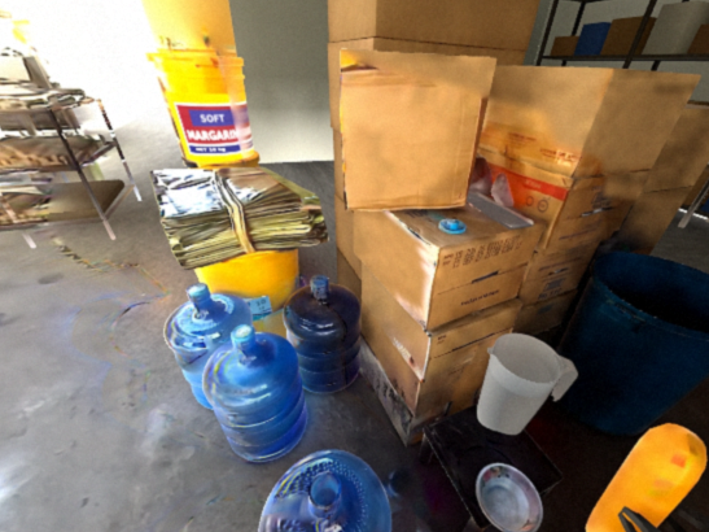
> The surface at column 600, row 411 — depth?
97.6 cm
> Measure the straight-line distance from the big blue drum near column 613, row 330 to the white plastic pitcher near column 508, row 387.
44.2 cm
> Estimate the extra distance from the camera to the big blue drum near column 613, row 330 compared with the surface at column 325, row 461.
22.8 cm
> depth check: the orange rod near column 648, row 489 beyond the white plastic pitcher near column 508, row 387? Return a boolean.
false
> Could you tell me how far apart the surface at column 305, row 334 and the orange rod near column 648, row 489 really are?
85.4 cm
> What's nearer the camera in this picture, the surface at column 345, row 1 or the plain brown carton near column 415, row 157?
the plain brown carton near column 415, row 157
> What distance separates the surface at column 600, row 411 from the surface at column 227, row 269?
139.4 cm
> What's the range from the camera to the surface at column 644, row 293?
107.4 cm
